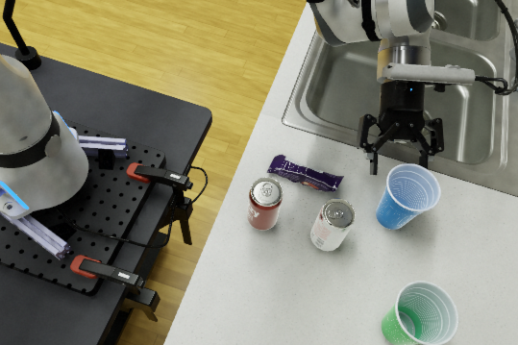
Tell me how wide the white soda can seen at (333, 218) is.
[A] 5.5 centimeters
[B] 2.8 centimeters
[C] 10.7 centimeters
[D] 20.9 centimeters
A
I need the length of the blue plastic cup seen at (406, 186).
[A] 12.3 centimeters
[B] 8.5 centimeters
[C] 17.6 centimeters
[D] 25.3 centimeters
A
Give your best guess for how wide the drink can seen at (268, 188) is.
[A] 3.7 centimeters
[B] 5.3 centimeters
B
